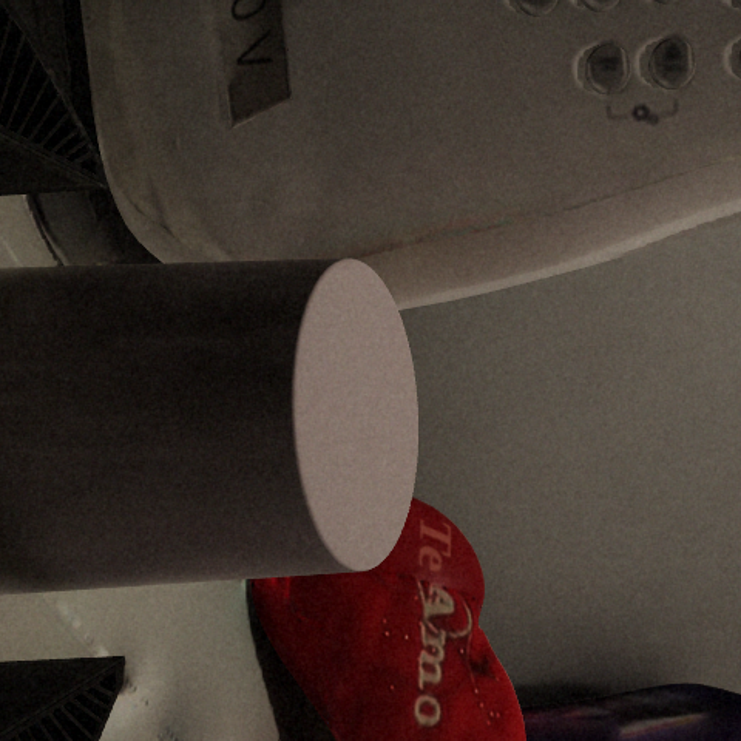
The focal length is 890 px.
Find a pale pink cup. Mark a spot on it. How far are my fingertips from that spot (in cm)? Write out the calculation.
Where the fingertips would meet: pixel (101, 447), depth ≈ 19.4 cm
Pale pink cup: pixel (148, 402), depth ≈ 13.7 cm
Forward = object depth - fingertip depth = 13.7 - 19.4 = -5.7 cm
Right of the fingertips ≈ 2.9 cm
Down from the fingertips ≈ -1.2 cm
Total distance = √(forward² + right² + down²) = √((-5.7)² + 2.9² + (-1.2)²) = 6.5 cm
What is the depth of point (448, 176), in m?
0.22
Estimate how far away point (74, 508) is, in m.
0.14
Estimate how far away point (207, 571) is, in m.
0.15
